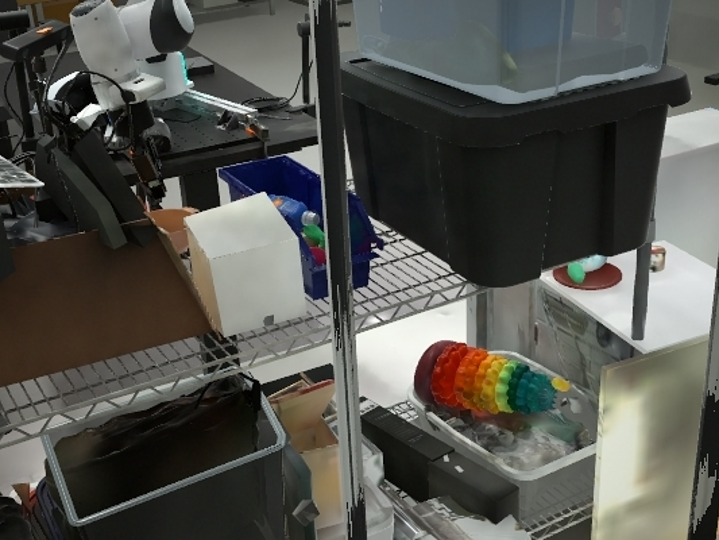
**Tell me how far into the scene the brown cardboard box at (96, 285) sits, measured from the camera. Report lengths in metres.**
1.5

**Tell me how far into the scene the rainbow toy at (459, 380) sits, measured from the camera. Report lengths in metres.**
2.1

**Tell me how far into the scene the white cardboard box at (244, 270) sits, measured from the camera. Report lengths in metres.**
1.5

